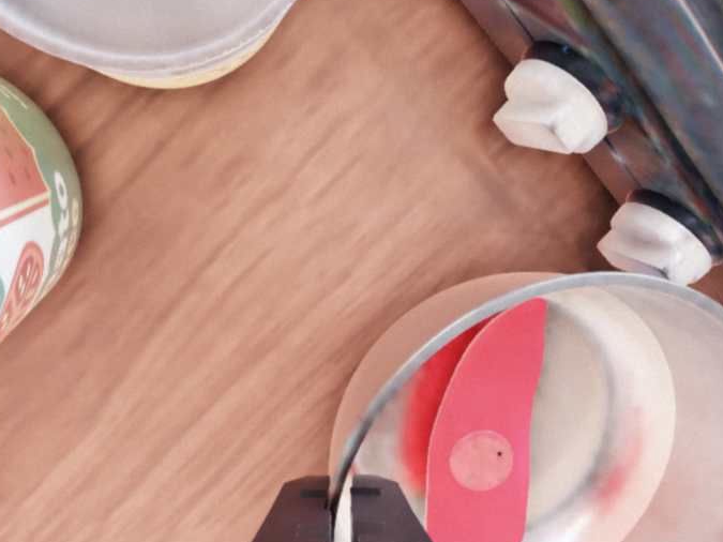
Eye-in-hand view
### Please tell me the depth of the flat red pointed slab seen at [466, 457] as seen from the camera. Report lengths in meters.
0.169 m

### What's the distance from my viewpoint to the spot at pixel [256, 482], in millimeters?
175 mm

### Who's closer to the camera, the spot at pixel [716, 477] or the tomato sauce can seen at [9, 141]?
The tomato sauce can seen at [9, 141]

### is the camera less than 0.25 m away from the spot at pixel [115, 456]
Yes

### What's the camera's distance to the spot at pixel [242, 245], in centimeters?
15.7 cm

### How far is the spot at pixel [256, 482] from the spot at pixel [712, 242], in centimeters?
13.7 cm

